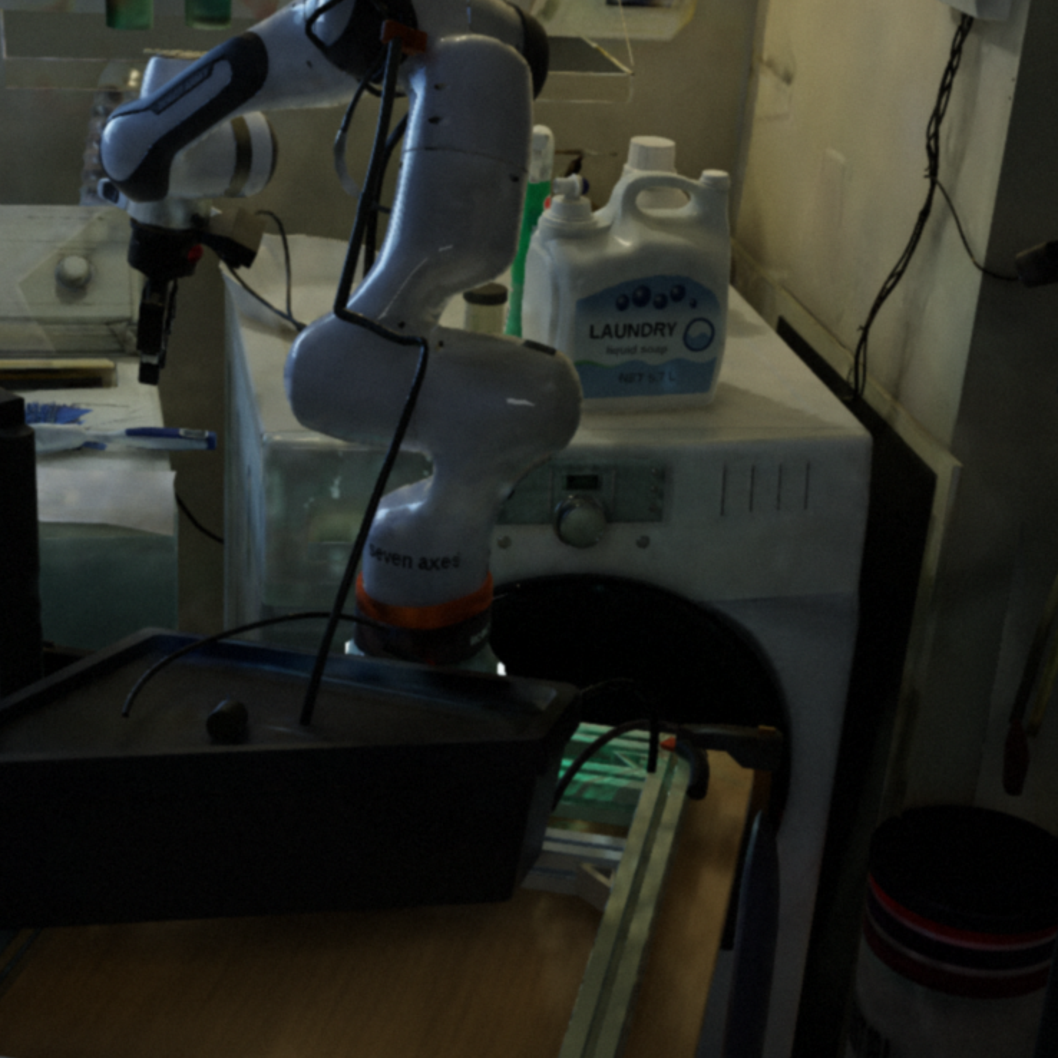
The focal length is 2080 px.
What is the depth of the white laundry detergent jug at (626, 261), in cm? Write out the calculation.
Physical span ≈ 26.1 cm
Edge pixels: (626, 176), (626, 411)
Span in the image = 411 - 176 = 235 px
Depth = focal length × physical span / span in the image = 2080 × 26.1 / 235 = 231.0 cm
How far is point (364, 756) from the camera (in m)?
1.577
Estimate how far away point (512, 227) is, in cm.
175.2
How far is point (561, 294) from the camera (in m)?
2.296
